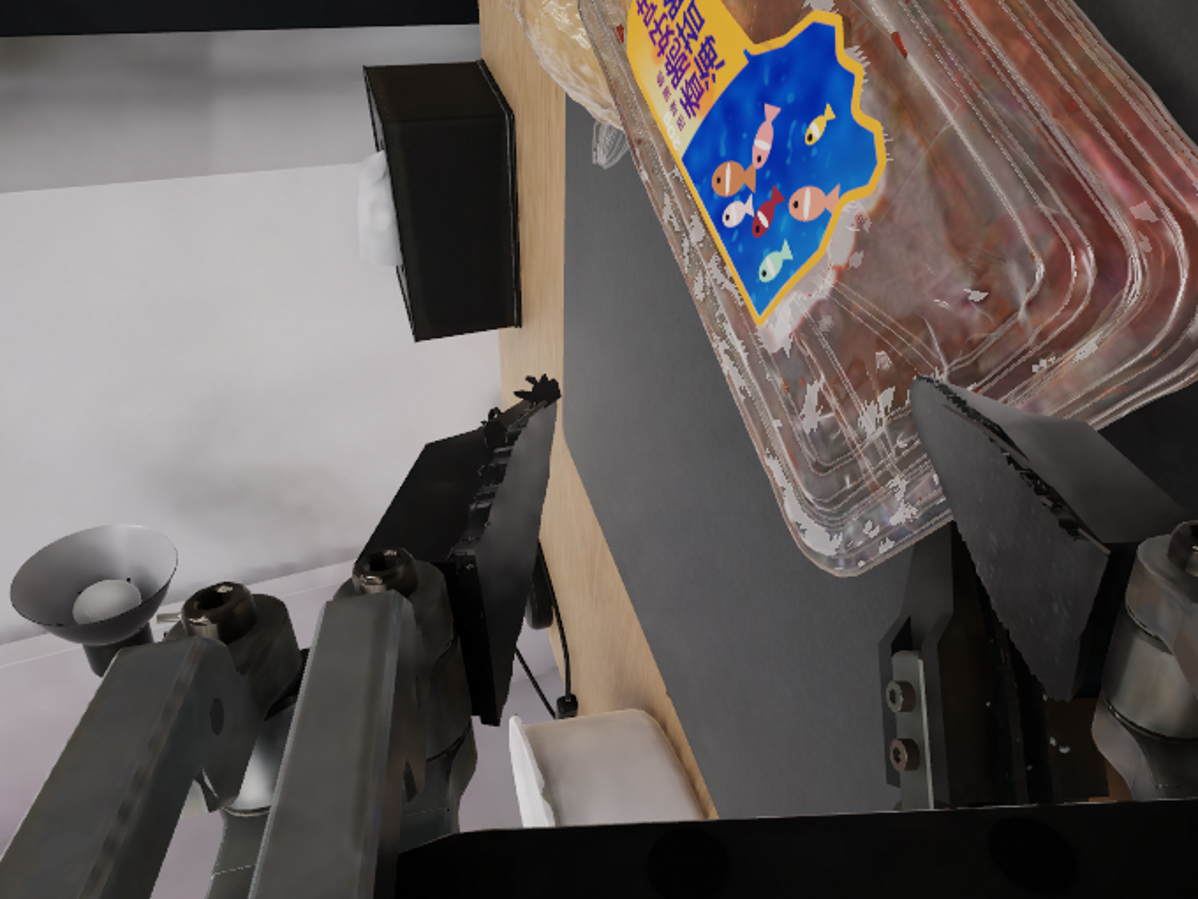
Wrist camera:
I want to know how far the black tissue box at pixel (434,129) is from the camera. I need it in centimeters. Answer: The depth is 57.1 centimeters.
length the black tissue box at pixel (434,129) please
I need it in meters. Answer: It measures roughly 0.223 meters.
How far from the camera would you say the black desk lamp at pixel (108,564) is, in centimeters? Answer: Maybe 74.9 centimeters.
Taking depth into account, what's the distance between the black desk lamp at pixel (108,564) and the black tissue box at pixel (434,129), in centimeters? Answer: 53.6 centimeters or so.
